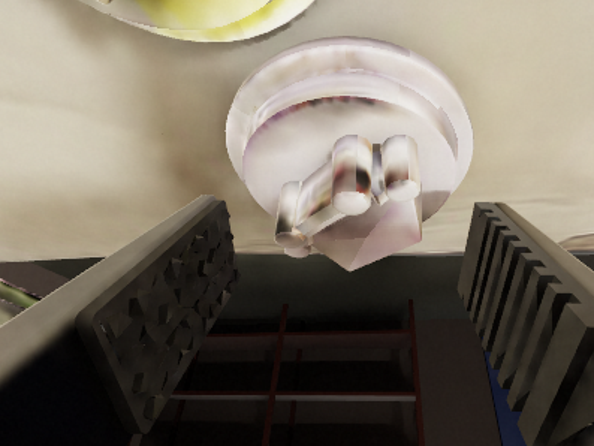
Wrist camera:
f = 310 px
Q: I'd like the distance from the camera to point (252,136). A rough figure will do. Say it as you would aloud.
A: seven centimetres
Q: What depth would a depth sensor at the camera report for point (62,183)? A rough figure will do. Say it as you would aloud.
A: twelve centimetres
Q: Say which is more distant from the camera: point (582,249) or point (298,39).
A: point (582,249)
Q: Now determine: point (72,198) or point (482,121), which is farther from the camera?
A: point (72,198)
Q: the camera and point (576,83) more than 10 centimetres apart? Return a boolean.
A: false
